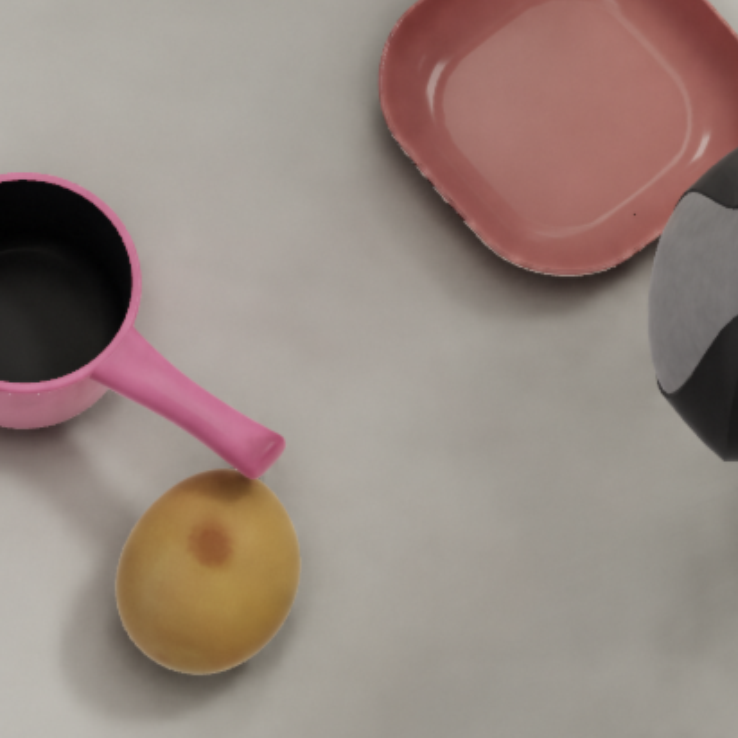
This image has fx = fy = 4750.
<question>What distance is there between the pink saucepan located at x=38, y=261 and the yellow oval food located at x=185, y=552?
(A) 0.07 m (B) 0.31 m (C) 0.64 m (D) 0.15 m</question>
<answer>(D)</answer>
<question>the camera and the pink square plate located at x=559, y=139 more than 1 m apart?
(A) Yes (B) No</question>
<answer>(A)</answer>
<question>Depth to the yellow oval food located at x=185, y=552, please.
(A) 12.08 m (B) 6.30 m (C) 3.28 m (D) 1.71 m</question>
<answer>(D)</answer>
<question>If you measured straight from the pink square plate located at x=559, y=139 to the point at x=115, y=602 with a ruler, what would you get?
(A) 0.25 m (B) 0.12 m</question>
<answer>(A)</answer>
<question>Can you tell how far the pink saucepan located at x=38, y=261 is from the camera?
(A) 1.80 m (B) 2.69 m</question>
<answer>(A)</answer>
<question>Please report the distance between the lens and the point at x=135, y=710.
(A) 1.75 m (B) 0.89 m</question>
<answer>(A)</answer>
<question>Along the viewing direction, how far away is the point at x=681, y=681?
(A) 1.76 m (B) 1.05 m</question>
<answer>(A)</answer>
<question>depth from camera for the point at x=115, y=602
(A) 1.76 m (B) 1.19 m</question>
<answer>(A)</answer>
